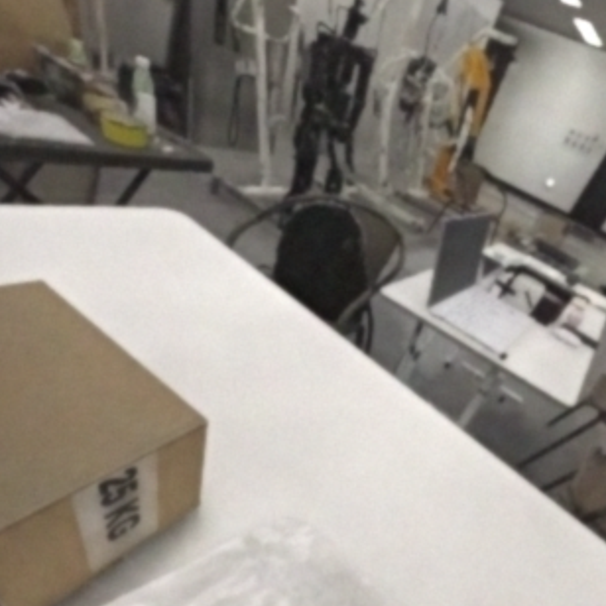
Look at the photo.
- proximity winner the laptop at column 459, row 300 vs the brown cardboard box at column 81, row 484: The brown cardboard box.
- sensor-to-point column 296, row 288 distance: 145.6 centimetres.
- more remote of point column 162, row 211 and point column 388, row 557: Point column 162, row 211.
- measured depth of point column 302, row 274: 143.2 centimetres.
